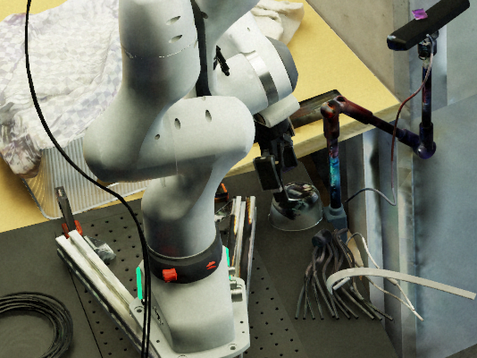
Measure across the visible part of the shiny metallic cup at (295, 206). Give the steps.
Real size ≈ 8.4 cm
Opposite edges: (295, 181), (295, 231)
Apparent size = 231 − 181 = 50 px
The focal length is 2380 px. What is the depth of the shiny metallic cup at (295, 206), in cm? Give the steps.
Distance from the camera = focal length × real size / apparent size = 2380 × 8.4 / 50 = 399.8 cm
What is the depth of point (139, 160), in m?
3.508
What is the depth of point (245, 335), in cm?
370.9
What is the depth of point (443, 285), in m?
3.805
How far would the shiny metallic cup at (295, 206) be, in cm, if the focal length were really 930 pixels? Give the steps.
Distance from the camera = focal length × real size / apparent size = 930 × 8.4 / 50 = 156.2 cm
